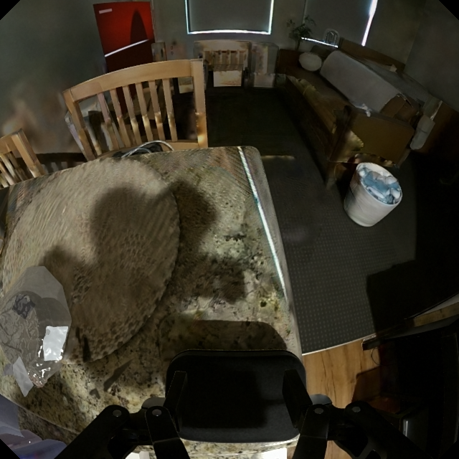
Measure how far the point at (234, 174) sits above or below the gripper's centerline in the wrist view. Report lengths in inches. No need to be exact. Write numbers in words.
Eight inches up.
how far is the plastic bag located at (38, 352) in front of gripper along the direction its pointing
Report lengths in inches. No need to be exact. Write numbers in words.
Two inches.
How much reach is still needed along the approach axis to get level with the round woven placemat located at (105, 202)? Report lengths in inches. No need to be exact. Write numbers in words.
Seven inches.
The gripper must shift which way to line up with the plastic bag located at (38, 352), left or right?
Left.
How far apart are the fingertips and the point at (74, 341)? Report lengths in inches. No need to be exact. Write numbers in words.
Nine inches.
